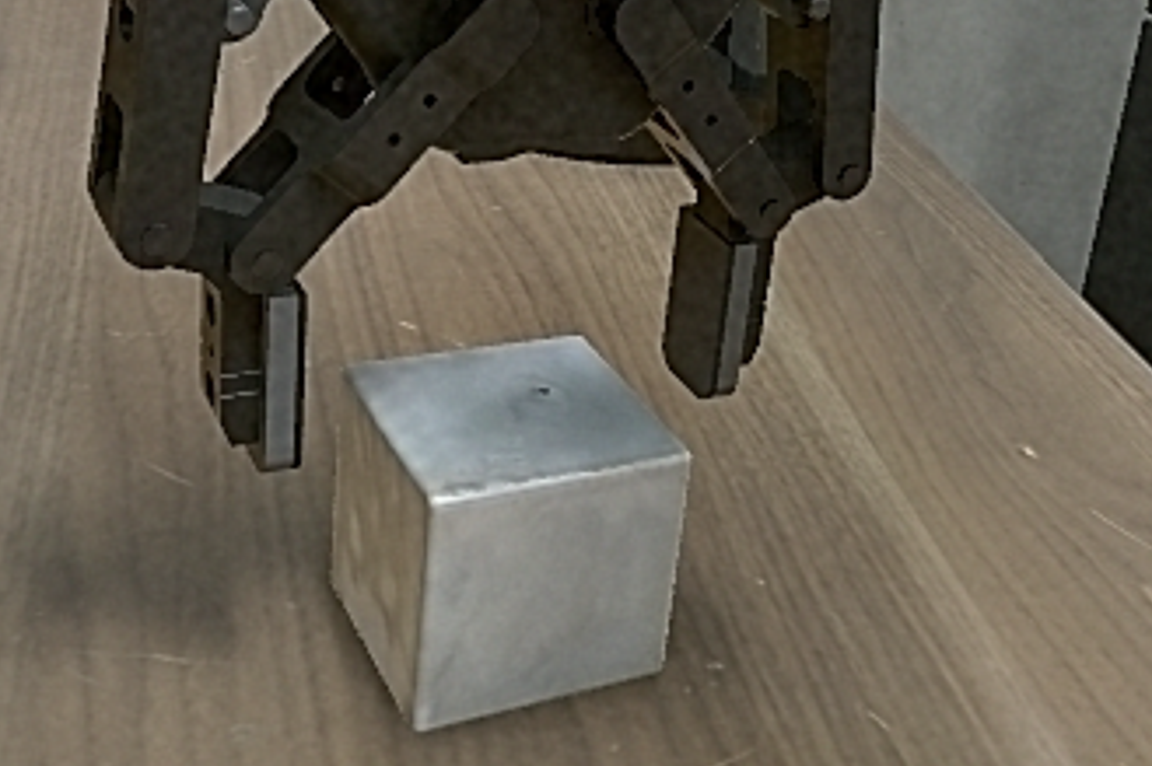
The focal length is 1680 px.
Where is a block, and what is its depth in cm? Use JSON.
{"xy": [460, 547], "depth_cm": 30.9}
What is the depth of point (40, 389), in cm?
41.7
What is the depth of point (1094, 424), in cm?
48.3
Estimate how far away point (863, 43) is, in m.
0.337
